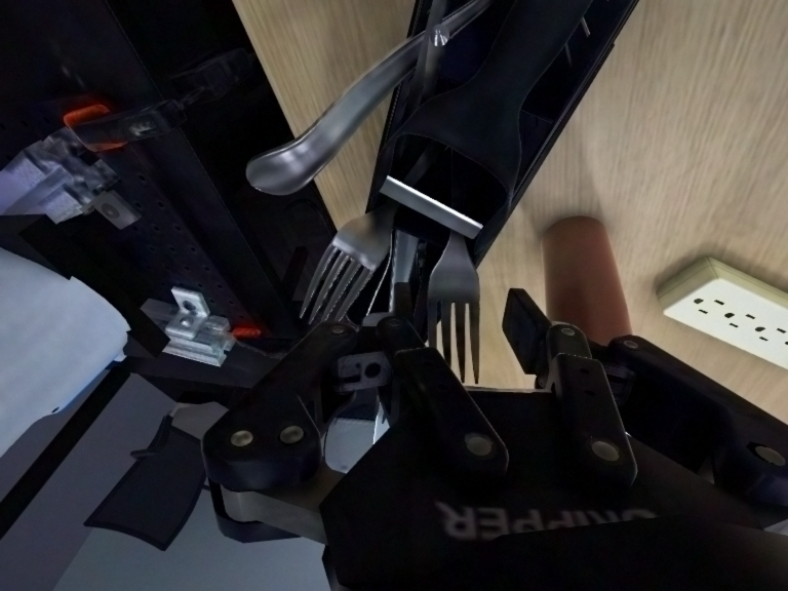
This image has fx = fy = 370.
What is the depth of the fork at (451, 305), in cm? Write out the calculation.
Physical size ≈ 2.5 cm
Edge pixels: (426, 305), (479, 305)
Size in the image = 479 − 426 = 53 px
Distance = focal length × physical size / size in the image = 370 × 2.5 / 53 = 17.5 cm
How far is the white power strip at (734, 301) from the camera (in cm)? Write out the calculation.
Physical size ≈ 5.6 cm
Edge pixels: (718, 338), (746, 274)
Size in the image = √((746 − 718)² + (338 − 274)²) = 70 px
Distance = focal length × physical size / size in the image = 370 × 5.6 / 70 = 29.6 cm
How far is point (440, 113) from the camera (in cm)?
12.9
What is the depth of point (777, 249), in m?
0.265
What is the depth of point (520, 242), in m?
0.308
